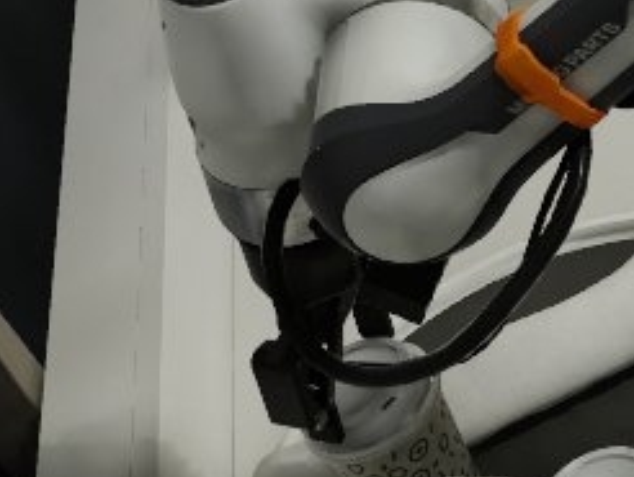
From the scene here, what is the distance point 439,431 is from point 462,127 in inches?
14.39

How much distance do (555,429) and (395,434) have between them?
6.22 inches

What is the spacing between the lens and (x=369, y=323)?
1.555m

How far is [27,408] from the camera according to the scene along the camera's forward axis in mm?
1771

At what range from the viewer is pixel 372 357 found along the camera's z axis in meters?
1.555

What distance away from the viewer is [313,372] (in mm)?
1475

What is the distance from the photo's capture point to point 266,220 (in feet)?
4.435

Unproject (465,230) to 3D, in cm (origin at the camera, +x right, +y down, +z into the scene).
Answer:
(7.3, -0.4, 125.5)

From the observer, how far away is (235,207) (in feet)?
4.526

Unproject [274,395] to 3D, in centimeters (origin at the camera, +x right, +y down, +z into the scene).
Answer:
(-2.4, 8.9, 145.1)

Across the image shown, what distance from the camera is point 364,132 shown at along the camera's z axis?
122.9 cm

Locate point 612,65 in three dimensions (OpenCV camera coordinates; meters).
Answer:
(0.138, -0.081, 1.194)

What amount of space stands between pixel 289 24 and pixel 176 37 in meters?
0.058

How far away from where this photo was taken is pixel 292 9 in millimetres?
1289

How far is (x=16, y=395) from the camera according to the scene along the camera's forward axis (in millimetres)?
1763

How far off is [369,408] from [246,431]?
0.988ft

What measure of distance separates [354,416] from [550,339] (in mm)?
166
